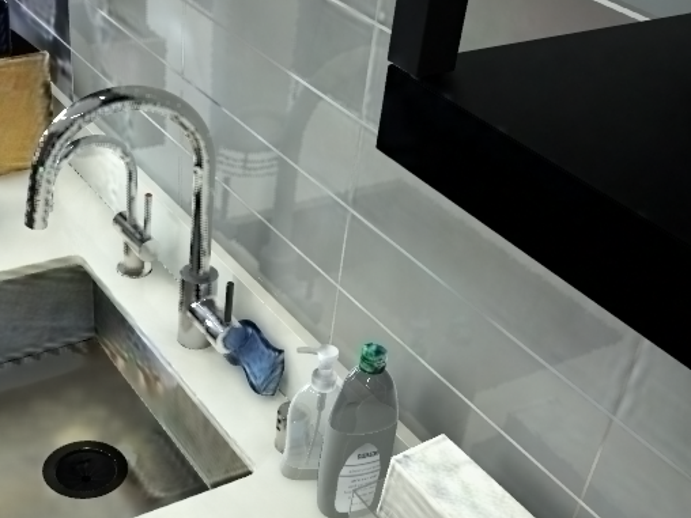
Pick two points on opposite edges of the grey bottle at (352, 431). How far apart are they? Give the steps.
Physical size ~ 7.9 cm
Opposite edges: (326, 426), (394, 439)
Size in pixels = sqrt((394 - 326)**2 + (439 - 426)**2) = 69 px
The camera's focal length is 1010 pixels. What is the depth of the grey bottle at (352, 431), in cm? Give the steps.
Distance = focal length * physical size / size in pixels = 1010 * 7.9 / 69 = 115.6 cm
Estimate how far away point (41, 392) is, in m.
1.602
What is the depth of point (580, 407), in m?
0.905
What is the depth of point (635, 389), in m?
0.843
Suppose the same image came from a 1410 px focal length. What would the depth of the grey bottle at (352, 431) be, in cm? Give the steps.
Distance = focal length * physical size / size in pixels = 1410 * 7.9 / 69 = 161.4 cm
